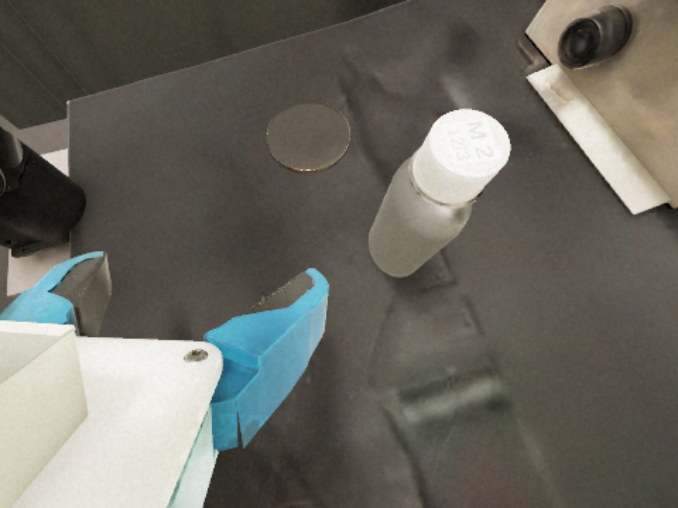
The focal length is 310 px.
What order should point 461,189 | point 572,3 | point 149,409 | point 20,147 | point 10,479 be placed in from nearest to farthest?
1. point 10,479
2. point 149,409
3. point 461,189
4. point 20,147
5. point 572,3

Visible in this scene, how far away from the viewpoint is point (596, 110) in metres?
0.37

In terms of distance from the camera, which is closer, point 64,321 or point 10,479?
point 10,479

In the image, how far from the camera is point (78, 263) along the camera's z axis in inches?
5.86

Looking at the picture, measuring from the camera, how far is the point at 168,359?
9.1 centimetres

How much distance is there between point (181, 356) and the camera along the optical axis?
0.09 metres

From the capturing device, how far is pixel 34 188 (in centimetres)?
24.4

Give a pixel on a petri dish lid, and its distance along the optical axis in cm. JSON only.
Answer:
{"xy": [300, 136], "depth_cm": 33.9}

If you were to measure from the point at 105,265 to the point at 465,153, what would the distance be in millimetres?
201

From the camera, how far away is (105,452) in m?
0.06

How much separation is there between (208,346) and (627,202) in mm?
407

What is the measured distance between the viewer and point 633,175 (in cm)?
35.0

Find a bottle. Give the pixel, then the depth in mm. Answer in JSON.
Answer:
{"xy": [411, 225], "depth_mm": 207}

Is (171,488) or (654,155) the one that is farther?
(654,155)

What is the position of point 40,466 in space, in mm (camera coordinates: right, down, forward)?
(-59, 42, 54)

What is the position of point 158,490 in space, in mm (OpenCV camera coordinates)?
(-35, 46, 56)

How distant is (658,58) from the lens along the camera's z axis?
1.025 ft

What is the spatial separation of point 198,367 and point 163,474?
0.03 metres
